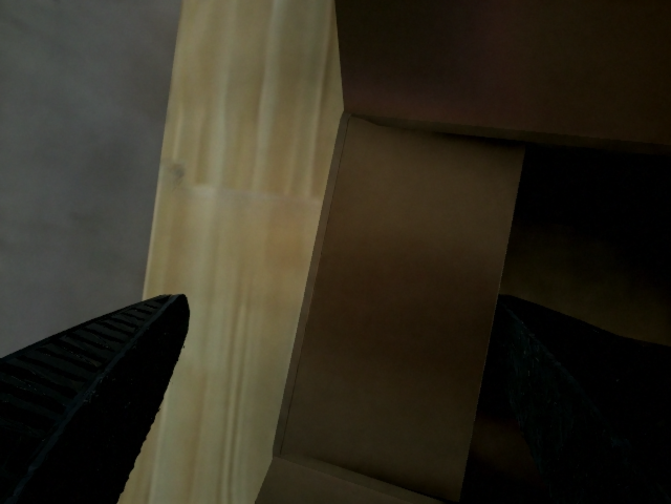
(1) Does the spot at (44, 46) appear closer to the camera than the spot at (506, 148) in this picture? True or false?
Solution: False.
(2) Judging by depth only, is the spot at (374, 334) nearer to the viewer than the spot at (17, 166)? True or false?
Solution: True.
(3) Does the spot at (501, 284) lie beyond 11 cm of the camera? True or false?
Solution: True.
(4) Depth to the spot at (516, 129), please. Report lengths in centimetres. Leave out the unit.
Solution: 10.6
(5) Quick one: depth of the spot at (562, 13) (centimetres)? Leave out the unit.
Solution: 8.7
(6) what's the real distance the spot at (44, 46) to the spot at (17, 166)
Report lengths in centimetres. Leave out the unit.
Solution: 10.4
